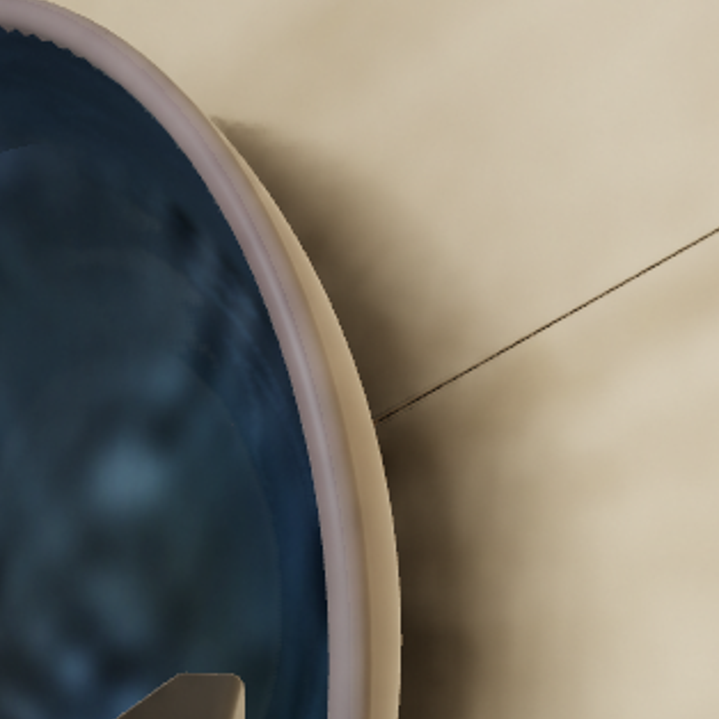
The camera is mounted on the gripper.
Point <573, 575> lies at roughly 26 cm from the camera.
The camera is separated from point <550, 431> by 26 cm.
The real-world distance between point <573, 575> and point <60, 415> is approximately 12 cm.
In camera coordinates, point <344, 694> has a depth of 22 cm.
